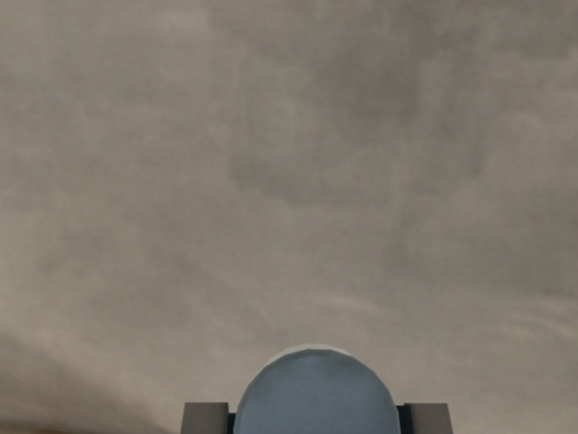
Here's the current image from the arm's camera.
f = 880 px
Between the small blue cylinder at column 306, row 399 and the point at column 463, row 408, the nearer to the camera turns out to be the small blue cylinder at column 306, row 399.
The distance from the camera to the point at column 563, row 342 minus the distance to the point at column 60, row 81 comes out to 2.5 cm.
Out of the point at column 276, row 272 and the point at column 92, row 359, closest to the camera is the point at column 276, row 272.
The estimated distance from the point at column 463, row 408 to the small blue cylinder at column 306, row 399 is 10.0 cm.
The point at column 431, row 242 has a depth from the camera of 15.5 cm.
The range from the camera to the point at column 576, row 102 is 12.4 cm.
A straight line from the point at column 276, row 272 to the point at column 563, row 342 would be 5.7 cm long.
